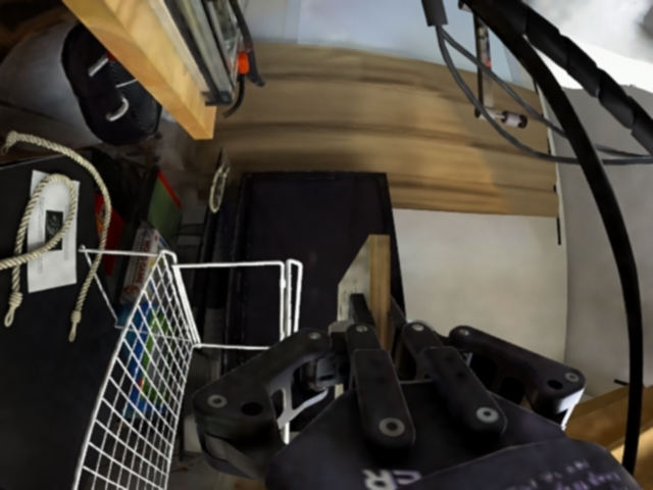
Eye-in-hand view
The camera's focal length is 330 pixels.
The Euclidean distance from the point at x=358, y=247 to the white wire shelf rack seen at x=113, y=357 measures 990 millimetres.
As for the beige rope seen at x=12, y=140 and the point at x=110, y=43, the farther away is the beige rope seen at x=12, y=140.
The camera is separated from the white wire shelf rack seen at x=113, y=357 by 303 millimetres.
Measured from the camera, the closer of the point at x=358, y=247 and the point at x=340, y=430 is the point at x=340, y=430.
